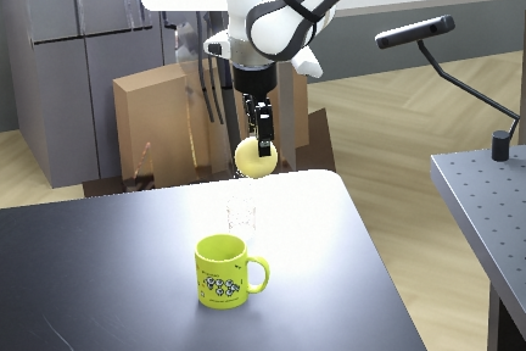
**the yellow green mug seen at <222, 262>, width
Reply in plain English.**
Measured across, the yellow green mug seen at <222, 262> comes to 12 cm.

**Camera-to-yellow green mug seen at <222, 262> range? Reply in plain English.**
The distance between the lens and the yellow green mug seen at <222, 262> is 207 cm.

**Report the depth value at the clear cylindrical container seen at <246, 209>. Reply in plain English.**
Looking through the camera, the clear cylindrical container seen at <246, 209> is about 227 cm away.

